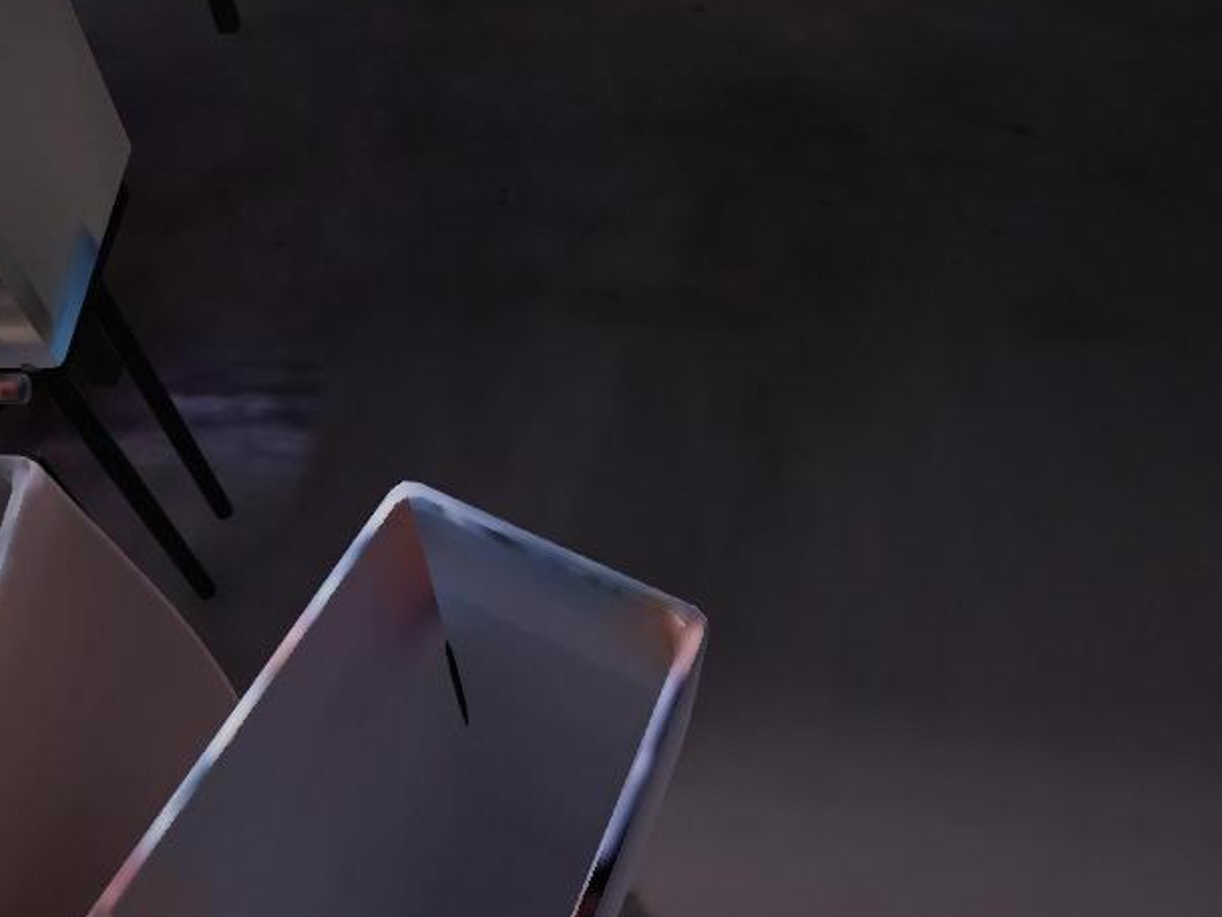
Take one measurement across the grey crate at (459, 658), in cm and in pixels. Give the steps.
Actual size ~ 20.2 cm
Edges: (231, 713), (627, 891)
Apparent size = sqrt((627 - 231)**2 + (891 - 713)**2) = 434 px
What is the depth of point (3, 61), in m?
0.65
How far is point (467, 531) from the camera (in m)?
0.54
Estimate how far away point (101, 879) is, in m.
0.63
